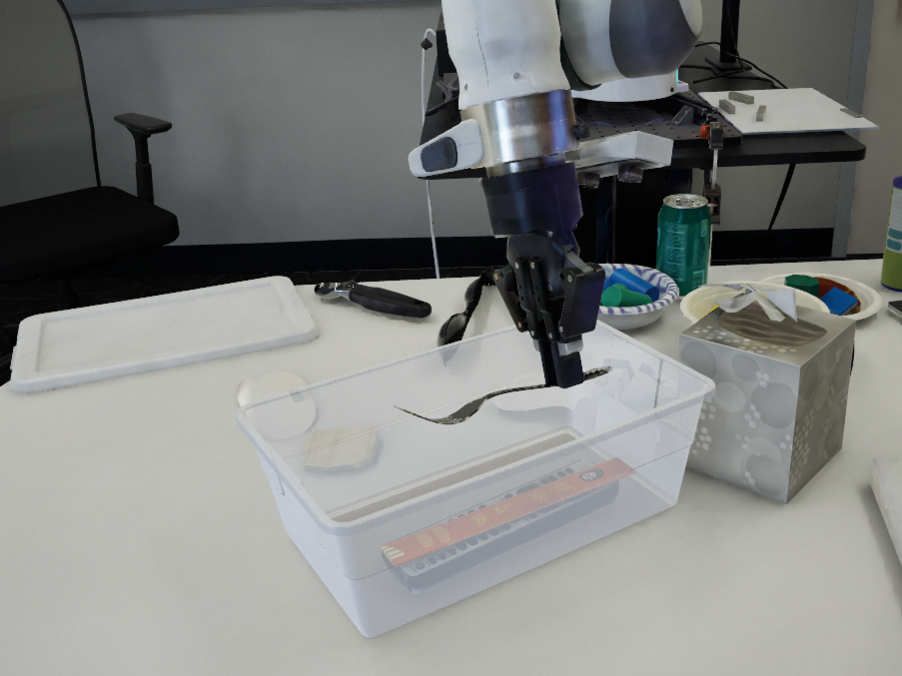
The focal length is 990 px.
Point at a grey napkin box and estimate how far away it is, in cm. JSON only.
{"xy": [801, 362], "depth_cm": 77.6}
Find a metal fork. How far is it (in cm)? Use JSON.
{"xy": [453, 417], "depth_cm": 74.9}
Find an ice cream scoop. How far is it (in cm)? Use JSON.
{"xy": [398, 301], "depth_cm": 120.0}
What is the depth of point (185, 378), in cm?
107.6
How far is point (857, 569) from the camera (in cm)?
74.1
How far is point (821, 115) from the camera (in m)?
1.452
